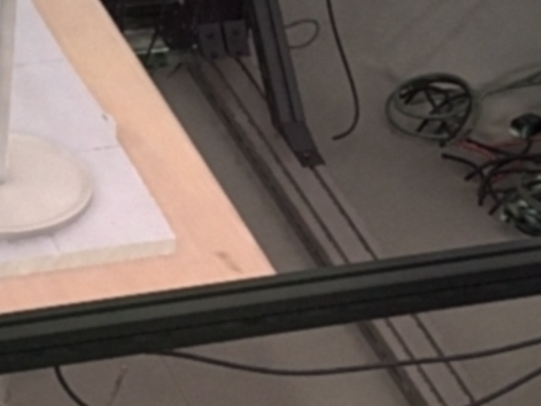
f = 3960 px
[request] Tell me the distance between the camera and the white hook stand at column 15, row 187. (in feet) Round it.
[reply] 14 feet
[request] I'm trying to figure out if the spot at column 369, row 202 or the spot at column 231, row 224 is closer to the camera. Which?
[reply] The spot at column 231, row 224
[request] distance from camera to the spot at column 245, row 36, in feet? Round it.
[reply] 19 feet
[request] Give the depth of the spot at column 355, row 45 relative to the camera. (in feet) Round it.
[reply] 20 feet
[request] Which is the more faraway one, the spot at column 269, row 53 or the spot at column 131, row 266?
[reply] The spot at column 269, row 53
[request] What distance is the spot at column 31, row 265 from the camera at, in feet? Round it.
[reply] 14 feet
